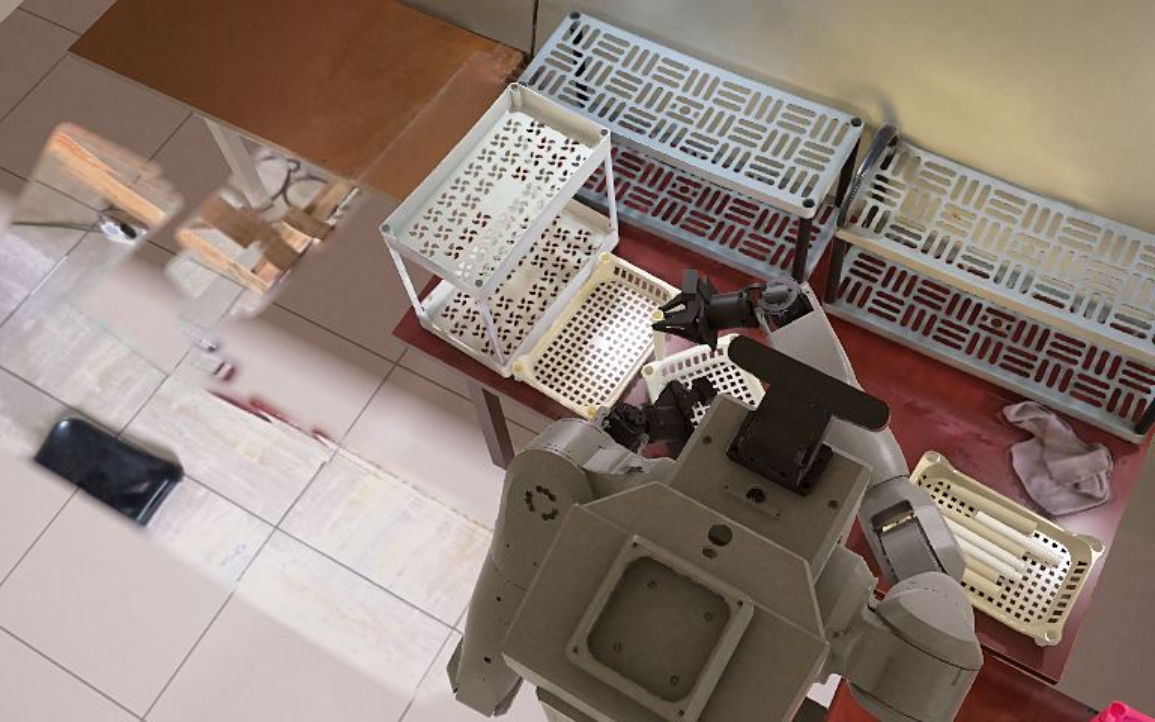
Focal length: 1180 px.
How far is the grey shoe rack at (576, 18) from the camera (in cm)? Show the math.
Physical size: about 32.4 cm
Edge pixels: (647, 231), (710, 63)
Size in pixels = sqrt((710 - 647)^2 + (231 - 63)^2) = 179 px
Depth = focal length * physical size / size in pixels = 1180 * 32.4 / 179 = 213.6 cm
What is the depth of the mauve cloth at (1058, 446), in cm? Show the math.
Physical size: about 17.8 cm
Edge pixels: (1049, 410), (1075, 513)
Size in pixels = sqrt((1075 - 1049)^2 + (513 - 410)^2) = 106 px
Depth = focal length * physical size / size in pixels = 1180 * 17.8 / 106 = 198.2 cm
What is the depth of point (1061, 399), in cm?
195.7
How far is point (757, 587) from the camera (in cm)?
109.5
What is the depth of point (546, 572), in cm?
112.3
